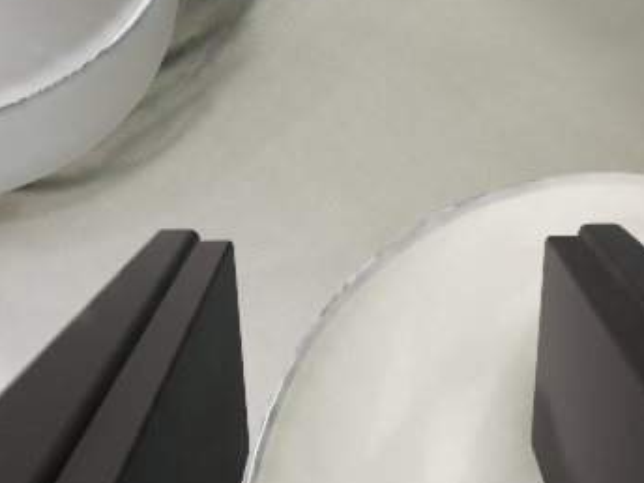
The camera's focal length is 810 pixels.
(1) Which one is more in the foreground, the spot at pixel (73,397) or the spot at pixel (302,365)?
Solution: the spot at pixel (73,397)
(2) What's the z-distance of the spot at pixel (379,429) from the camera in inches?
Solution: 5.1 inches
(3) Which lies at a shorter distance from the camera: the spot at pixel (483,274) or the spot at pixel (6,118)?
Solution: the spot at pixel (483,274)
(4) What depth does the camera see the spot at pixel (223,263) at in inches?
Solution: 2.7 inches
(5) Please give distance of the spot at pixel (223,263) from the spot at pixel (311,403). Measure in inches.
Solution: 2.1 inches
(6) The spot at pixel (311,403) is how far from the camera in inches?
Solution: 4.5 inches
